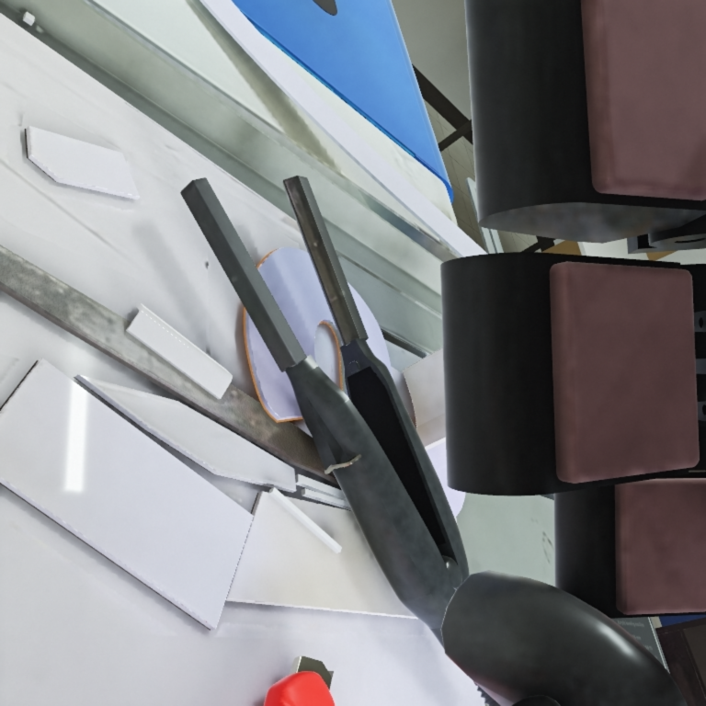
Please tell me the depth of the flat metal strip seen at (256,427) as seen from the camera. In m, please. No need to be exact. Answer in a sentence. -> Looking through the camera, the flat metal strip seen at (256,427) is about 0.32 meters away.
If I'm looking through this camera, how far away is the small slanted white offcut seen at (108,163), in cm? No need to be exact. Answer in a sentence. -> From the viewpoint of this photo, the small slanted white offcut seen at (108,163) is 33 centimeters away.
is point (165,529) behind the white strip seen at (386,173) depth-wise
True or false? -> false
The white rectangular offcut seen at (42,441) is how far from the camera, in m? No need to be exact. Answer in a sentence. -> The distance from the camera to the white rectangular offcut seen at (42,441) is 0.24 meters.
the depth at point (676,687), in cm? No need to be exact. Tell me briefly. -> Along the camera's viewing axis, point (676,687) is 11 centimeters out.
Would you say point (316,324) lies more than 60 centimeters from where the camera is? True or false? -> false
